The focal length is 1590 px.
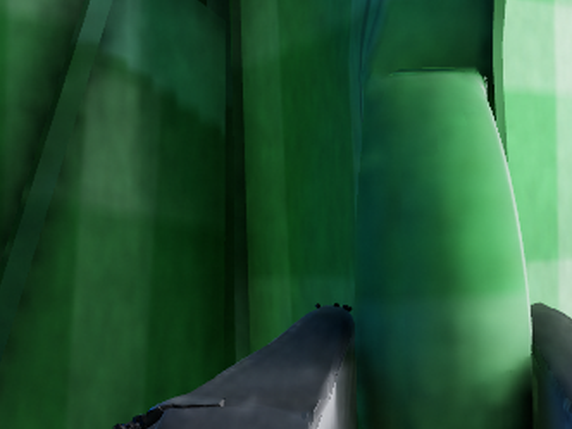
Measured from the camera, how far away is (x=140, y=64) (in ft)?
0.60

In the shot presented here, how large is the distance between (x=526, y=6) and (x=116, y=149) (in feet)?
0.27

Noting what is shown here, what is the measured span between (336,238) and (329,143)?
10mm

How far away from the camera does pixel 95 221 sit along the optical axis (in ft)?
0.57

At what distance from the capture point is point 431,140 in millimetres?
122

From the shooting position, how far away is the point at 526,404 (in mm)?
118

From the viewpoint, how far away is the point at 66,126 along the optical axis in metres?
0.17

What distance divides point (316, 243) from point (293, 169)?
11mm

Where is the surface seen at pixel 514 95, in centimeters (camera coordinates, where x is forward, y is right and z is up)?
(23.4, 3.4, 1.8)

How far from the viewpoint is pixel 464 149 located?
121 mm

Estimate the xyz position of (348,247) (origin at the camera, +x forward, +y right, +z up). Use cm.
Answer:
(15.9, 0.6, -0.3)

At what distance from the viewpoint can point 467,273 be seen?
11.6 centimetres

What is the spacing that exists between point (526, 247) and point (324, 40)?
79 mm

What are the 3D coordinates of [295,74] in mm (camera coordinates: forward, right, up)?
(178, 1, 16)

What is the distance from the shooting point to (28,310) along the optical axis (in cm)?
16.6

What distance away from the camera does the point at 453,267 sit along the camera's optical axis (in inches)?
4.56
